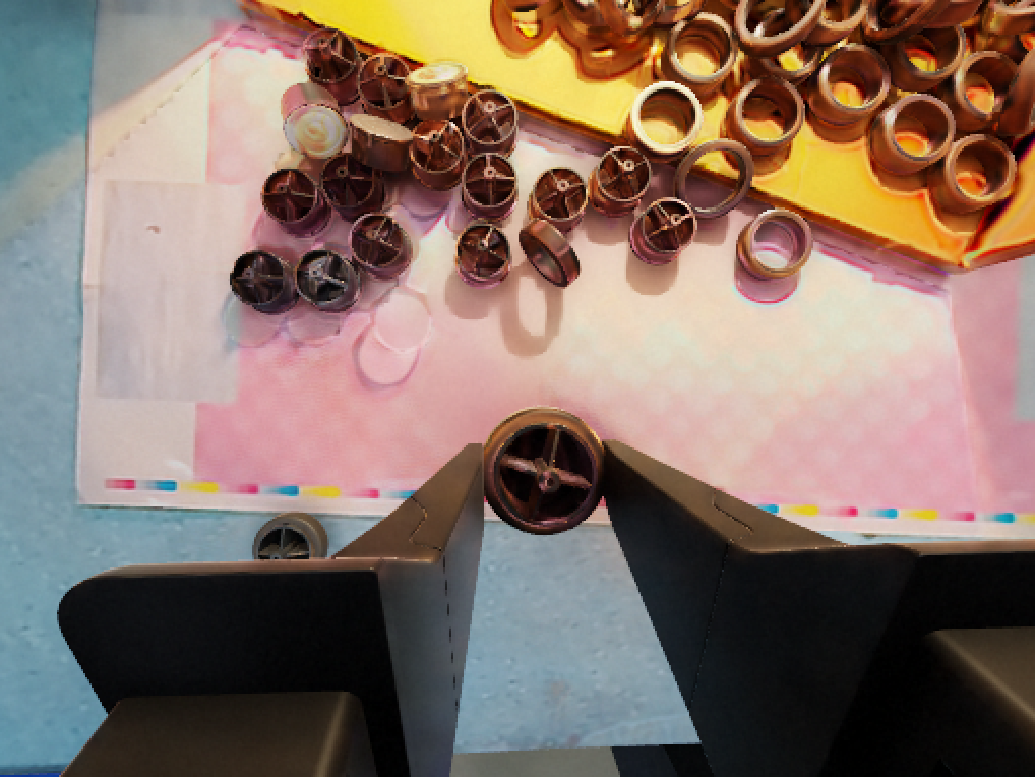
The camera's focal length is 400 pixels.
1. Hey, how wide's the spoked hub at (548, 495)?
2.6 cm.
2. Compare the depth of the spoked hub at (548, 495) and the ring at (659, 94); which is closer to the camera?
The spoked hub.
